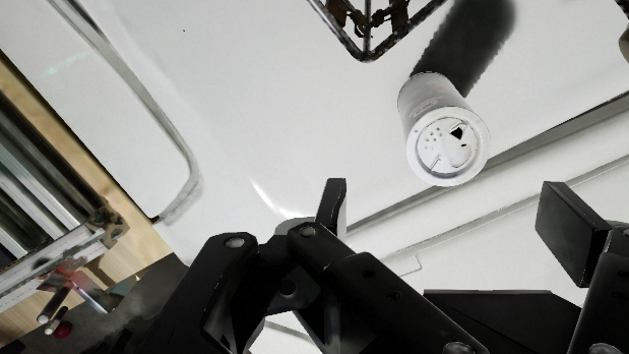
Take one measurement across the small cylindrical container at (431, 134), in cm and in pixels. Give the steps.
Physical span: about 4.0 cm
Opposite edges: (406, 156), (469, 104)
Span in the image = sqrt((469 - 406)^2 + (156 - 104)^2) = 82 px
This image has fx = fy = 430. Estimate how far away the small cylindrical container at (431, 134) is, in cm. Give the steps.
Distance from the camera = focal length * physical span / span in the image = 430 * 4.0 / 82 = 21.0 cm
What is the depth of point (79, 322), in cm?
151.9
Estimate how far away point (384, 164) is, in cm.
30.3
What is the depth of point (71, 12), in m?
0.287
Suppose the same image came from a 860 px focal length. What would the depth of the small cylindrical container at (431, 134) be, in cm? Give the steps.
Distance from the camera = focal length * physical span / span in the image = 860 * 4.0 / 82 = 42.0 cm
